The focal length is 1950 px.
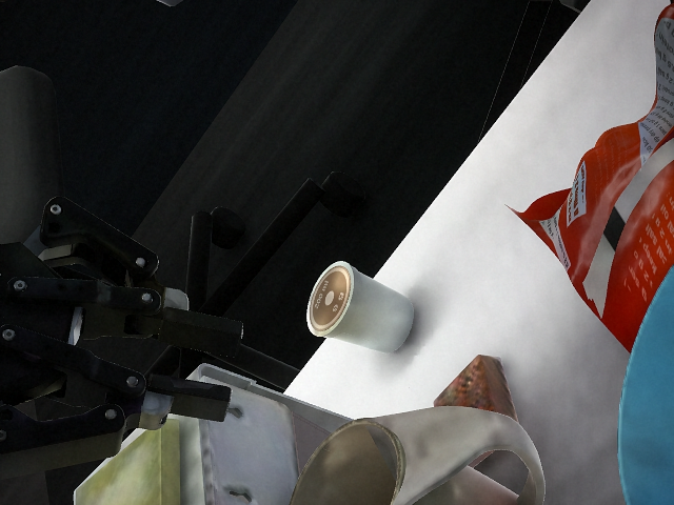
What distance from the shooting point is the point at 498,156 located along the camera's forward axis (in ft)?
3.463

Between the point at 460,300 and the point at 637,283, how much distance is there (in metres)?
0.231

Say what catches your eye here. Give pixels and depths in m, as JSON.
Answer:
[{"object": "coffee pod", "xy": [330, 308], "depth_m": 1.052}]

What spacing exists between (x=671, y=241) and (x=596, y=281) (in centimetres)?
4.0

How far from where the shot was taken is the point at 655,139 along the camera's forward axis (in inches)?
32.22

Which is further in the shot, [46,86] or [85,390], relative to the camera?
[46,86]

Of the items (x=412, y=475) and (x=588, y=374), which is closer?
(x=412, y=475)

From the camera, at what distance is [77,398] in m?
0.867

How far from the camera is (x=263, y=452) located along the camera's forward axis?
934 mm

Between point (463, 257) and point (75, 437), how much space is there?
0.291 meters

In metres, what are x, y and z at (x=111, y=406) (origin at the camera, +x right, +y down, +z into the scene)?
(-0.098, 0.067, 0.844)

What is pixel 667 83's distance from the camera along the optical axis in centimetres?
84.0

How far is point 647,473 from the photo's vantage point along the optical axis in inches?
30.67

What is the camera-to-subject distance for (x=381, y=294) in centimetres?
105.6

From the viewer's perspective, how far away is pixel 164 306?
0.883 m

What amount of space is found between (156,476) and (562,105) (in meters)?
0.291

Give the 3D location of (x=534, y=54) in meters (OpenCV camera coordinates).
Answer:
(0.208, -0.209, 2.051)

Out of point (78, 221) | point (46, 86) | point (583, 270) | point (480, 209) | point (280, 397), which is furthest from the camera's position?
point (46, 86)
